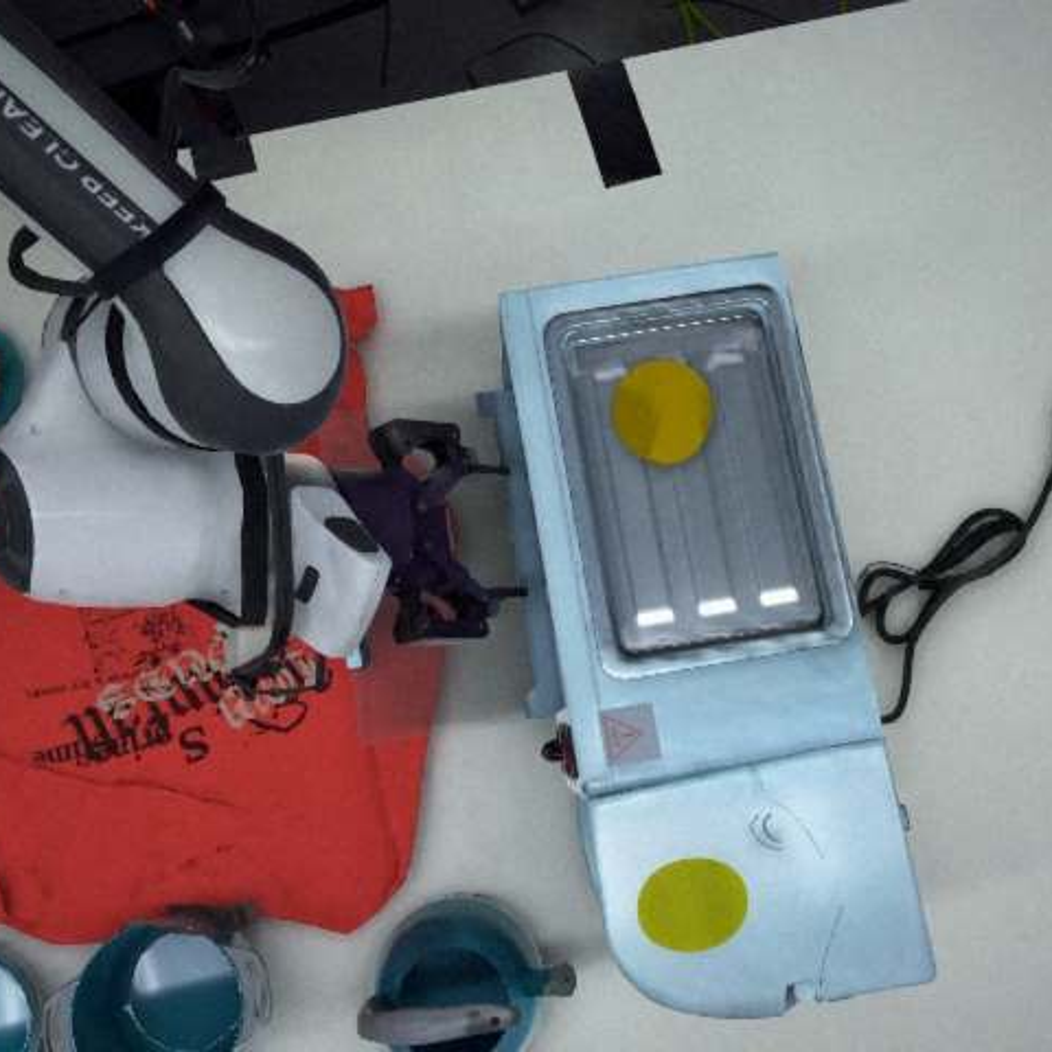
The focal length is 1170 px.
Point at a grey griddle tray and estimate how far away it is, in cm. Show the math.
Pixel: (660, 531)
Edge pixels: (665, 298), (730, 661)
Apparent span = √((730 − 665)² + (661 − 298)²) = 369 px
Physical span ≈ 22.8 cm
Depth = focal length × physical span ÷ apparent span = 1170 × 22.8 ÷ 369 = 72.3 cm
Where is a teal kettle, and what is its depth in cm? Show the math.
Pixel: (470, 980)
Edge pixels: (372, 974), (575, 974)
Apparent span = 575 − 372 = 203 px
Physical span ≈ 14.2 cm
Depth = focal length × physical span ÷ apparent span = 1170 × 14.2 ÷ 203 = 81.8 cm
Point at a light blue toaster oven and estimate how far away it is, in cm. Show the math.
Pixel: (750, 886)
Edge pixels: (523, 289), (686, 1012)
Apparent span = √((686 − 523)² + (1012 − 289)²) = 741 px
Physical span ≈ 43.7 cm
Depth = focal length × physical span ÷ apparent span = 1170 × 43.7 ÷ 741 = 69.0 cm
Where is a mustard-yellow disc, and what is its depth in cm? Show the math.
Pixel: (660, 430)
Edge pixels: (616, 388), (707, 433)
Apparent span = √((707 − 616)² + (433 − 388)²) = 102 px
Physical span ≈ 6.3 cm
Depth = focal length × physical span ÷ apparent span = 1170 × 6.3 ÷ 102 = 72.3 cm
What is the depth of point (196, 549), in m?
0.586
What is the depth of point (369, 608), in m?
0.620
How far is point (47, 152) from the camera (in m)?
0.463
